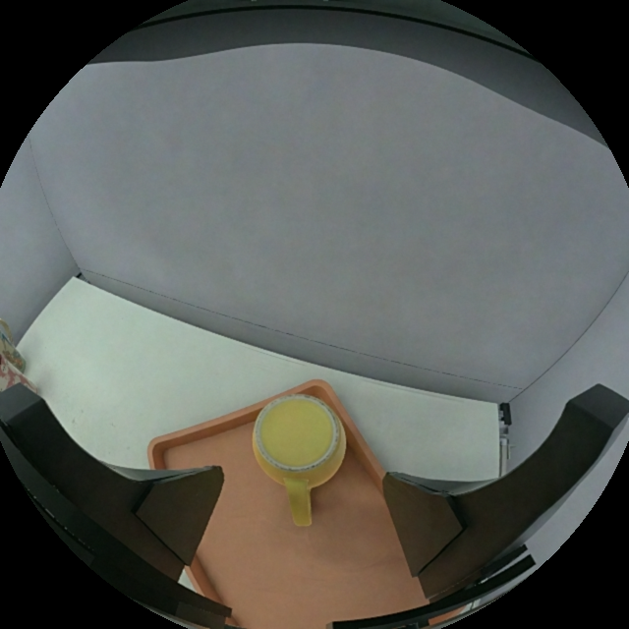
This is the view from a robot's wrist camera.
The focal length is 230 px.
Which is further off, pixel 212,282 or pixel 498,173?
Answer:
pixel 212,282
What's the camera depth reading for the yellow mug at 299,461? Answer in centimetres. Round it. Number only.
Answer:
13
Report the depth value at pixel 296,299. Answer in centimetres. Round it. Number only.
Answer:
29
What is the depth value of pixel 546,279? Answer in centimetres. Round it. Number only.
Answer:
16
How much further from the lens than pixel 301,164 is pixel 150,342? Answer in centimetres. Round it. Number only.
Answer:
15
